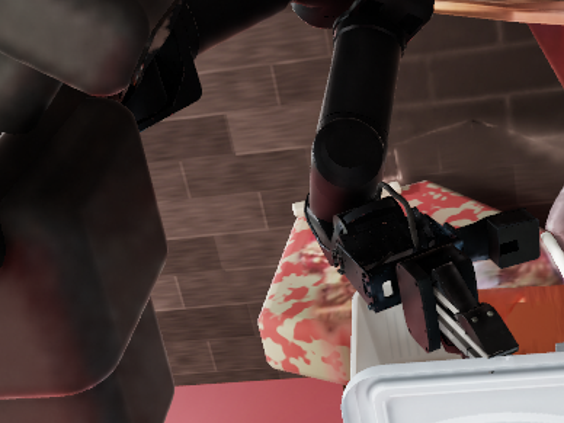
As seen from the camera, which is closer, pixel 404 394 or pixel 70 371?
pixel 70 371

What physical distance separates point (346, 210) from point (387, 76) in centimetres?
15.7

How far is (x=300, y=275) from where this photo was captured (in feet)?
6.458

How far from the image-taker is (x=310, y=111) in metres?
2.244

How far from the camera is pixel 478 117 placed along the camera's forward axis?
2193mm

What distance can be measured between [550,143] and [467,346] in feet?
4.825

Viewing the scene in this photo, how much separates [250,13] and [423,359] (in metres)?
0.582

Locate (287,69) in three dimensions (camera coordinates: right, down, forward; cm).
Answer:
(1.1, -31.4, 220.2)

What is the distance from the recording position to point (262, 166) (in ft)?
7.645

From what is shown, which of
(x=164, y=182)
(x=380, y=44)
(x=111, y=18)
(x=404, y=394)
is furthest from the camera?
(x=164, y=182)

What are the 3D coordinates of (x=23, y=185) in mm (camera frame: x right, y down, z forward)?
(-183, -18, 713)

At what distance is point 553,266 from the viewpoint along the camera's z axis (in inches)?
71.49

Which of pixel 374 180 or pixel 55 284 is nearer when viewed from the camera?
pixel 55 284

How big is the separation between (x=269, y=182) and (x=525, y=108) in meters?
0.611

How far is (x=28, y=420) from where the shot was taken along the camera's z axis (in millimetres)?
794

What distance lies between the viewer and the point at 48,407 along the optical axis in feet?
2.574

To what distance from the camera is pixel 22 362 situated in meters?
0.732

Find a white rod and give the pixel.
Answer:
(556,249)
